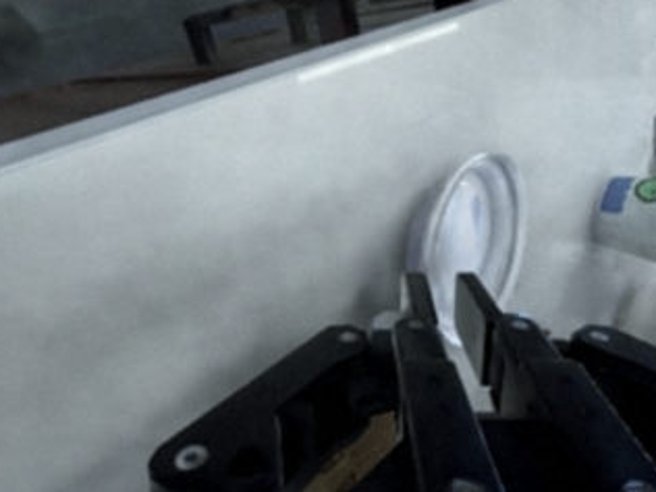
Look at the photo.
Query: What is the remaining forward travel for the fingers to reach the spot at pixel <654, 117>?
Result: The spot at pixel <654, 117> is 30.8 centimeters ahead.
Query: Is the spot at pixel <472, 115> at a distance of less than 14 centimeters from the tips of the gripper fingers? Answer yes or no.
Result: Yes
Query: Relative to the TCP, is the spot at pixel <654, 117> off to the right? Answer yes or no.
Result: Yes
Query: I'm aiming for the spot at pixel <239, 9>: left or right from here?
Result: left
Query: Going 40 centimeters along the direction the fingers point: short of the spot at pixel <239, 9> still? Answer yes or no.
Result: No
